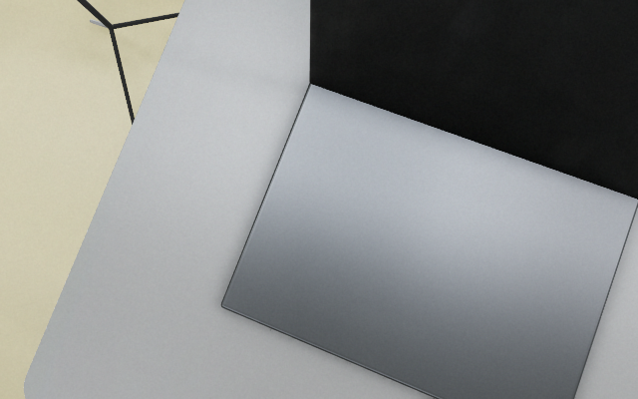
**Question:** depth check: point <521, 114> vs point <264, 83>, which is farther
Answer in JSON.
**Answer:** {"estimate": "point <264, 83>"}

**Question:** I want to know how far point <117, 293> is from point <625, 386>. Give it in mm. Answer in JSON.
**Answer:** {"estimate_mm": 513}

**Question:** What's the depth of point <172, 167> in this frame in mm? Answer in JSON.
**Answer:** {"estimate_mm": 399}

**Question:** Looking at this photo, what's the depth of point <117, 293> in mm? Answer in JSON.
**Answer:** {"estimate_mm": 390}

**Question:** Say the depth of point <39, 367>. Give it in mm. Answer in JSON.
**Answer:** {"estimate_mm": 389}

